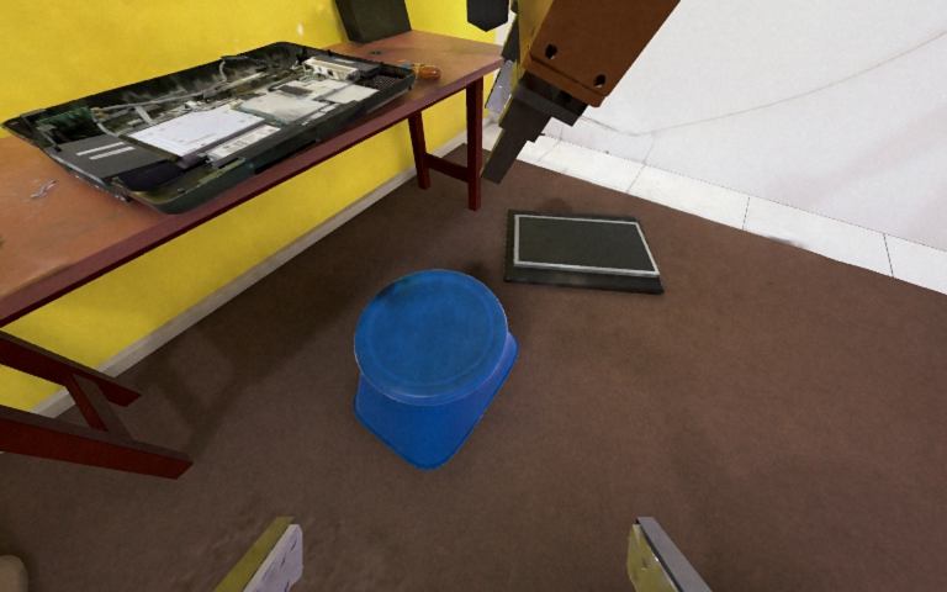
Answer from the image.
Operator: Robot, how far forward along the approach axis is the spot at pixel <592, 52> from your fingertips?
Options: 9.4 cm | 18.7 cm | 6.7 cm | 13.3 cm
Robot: 6.7 cm
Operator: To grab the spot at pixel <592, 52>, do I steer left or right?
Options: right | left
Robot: right
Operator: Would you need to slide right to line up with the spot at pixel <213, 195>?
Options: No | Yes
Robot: No
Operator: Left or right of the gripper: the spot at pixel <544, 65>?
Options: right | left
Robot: right
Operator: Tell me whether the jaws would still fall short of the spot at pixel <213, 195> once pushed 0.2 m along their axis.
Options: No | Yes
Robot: Yes
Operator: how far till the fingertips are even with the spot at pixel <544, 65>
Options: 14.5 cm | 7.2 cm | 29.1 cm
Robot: 7.2 cm
